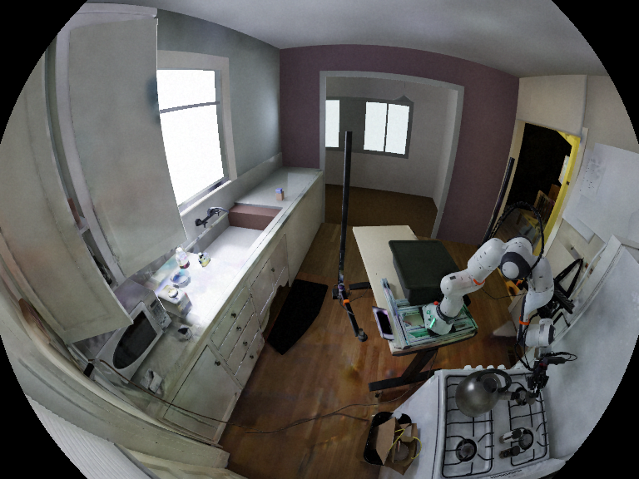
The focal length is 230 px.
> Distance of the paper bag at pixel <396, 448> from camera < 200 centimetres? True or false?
True
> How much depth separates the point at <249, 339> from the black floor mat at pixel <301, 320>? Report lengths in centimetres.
Approximately 56.2 centimetres
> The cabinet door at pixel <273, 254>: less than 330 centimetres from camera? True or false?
True
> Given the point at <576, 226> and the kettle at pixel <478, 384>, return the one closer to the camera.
The kettle at pixel <478, 384>
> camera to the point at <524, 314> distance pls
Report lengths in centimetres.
Approximately 61.3 centimetres
